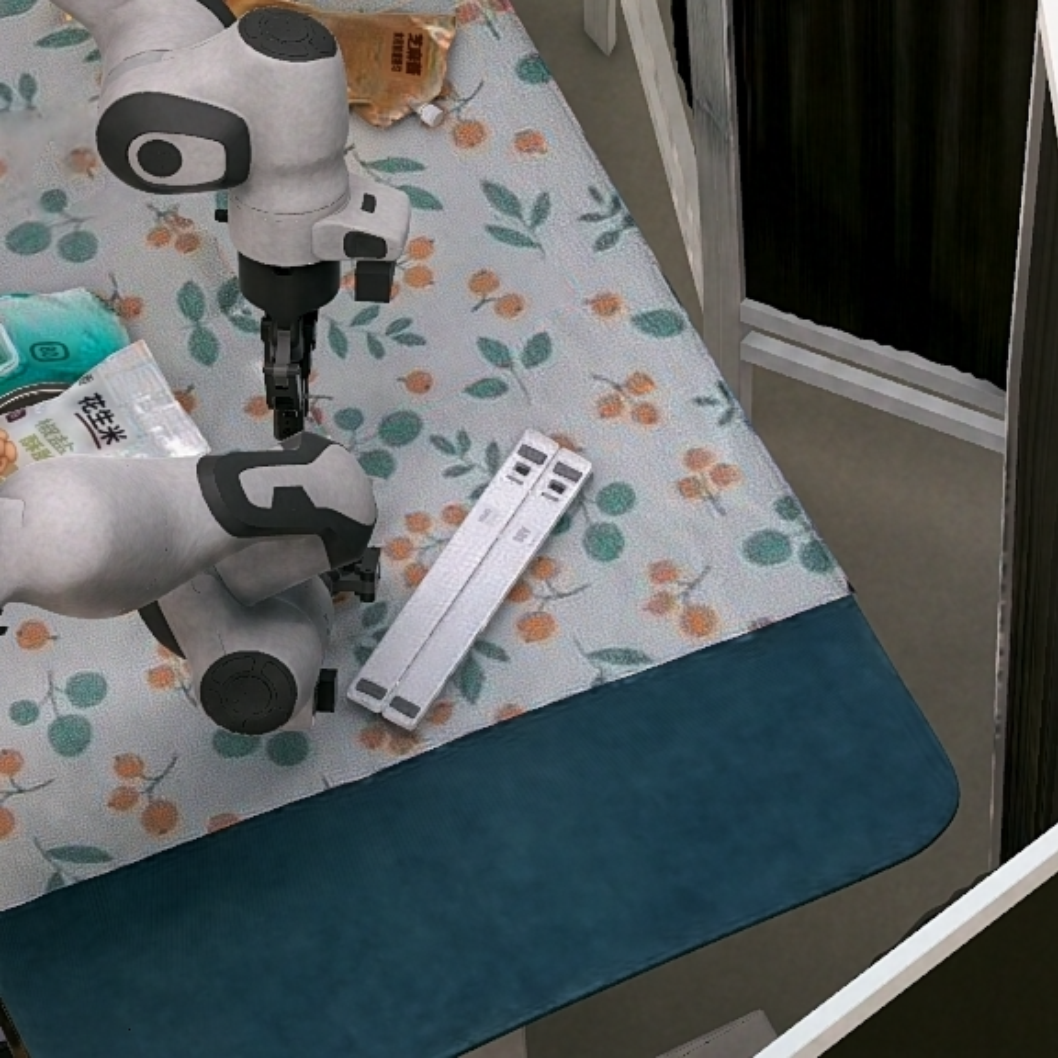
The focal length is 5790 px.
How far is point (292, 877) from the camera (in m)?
4.308
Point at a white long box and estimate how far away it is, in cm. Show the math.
Position in the image: (454, 614)
Edge pixels: (438, 558), (501, 602)
Size in the image = √((501 - 438)² + (602 - 558)²) = 77 px
Physical size ≈ 6.2 cm
Depth = focal length × physical size / size in the image = 5790 × 6.2 / 77 = 466.2 cm
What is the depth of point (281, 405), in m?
4.262
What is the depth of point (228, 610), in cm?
410.3
